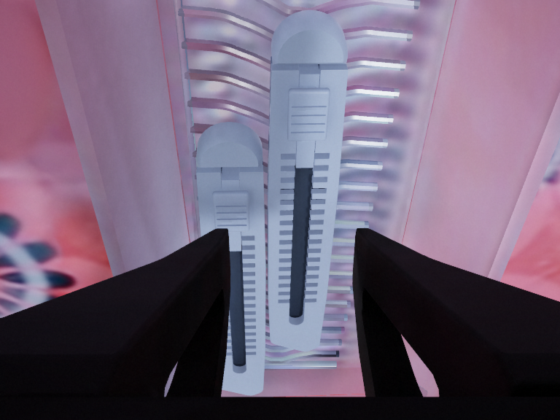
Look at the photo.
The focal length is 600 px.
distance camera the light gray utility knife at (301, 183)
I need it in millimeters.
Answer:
202 mm or so.
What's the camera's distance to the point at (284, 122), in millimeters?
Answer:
Close to 178 mm.
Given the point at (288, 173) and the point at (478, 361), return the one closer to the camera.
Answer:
That's the point at (478, 361).
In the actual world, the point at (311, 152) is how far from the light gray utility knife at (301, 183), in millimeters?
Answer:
They're about 18 mm apart.
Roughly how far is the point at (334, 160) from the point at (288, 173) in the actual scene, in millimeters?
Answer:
Approximately 15 mm.
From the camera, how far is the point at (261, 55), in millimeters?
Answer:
180 mm from the camera.
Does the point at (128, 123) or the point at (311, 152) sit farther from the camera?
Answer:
The point at (311, 152) is farther.
